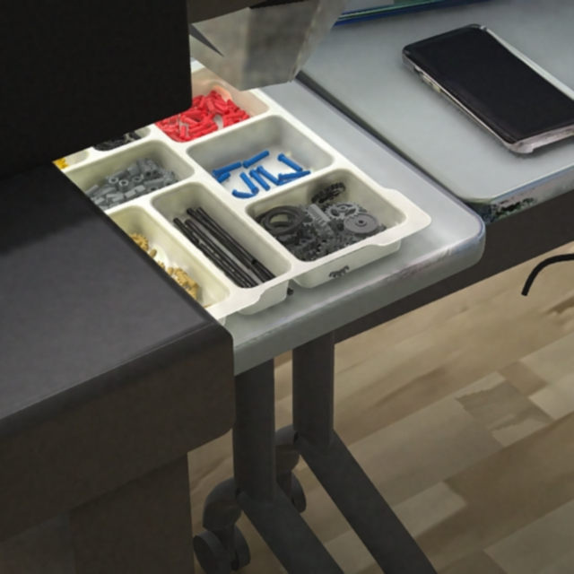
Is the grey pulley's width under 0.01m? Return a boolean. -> False
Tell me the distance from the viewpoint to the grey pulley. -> ~1.19m
